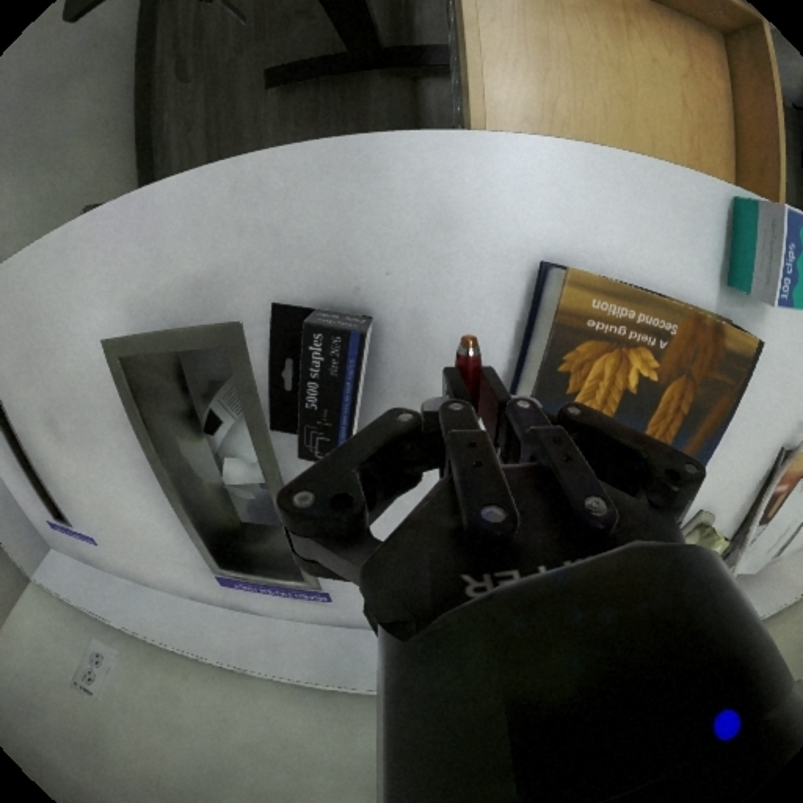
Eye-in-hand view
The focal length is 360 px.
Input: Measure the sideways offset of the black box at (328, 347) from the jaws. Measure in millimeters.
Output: left by 75 millimetres
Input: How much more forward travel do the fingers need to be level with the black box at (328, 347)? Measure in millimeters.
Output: 54 millimetres
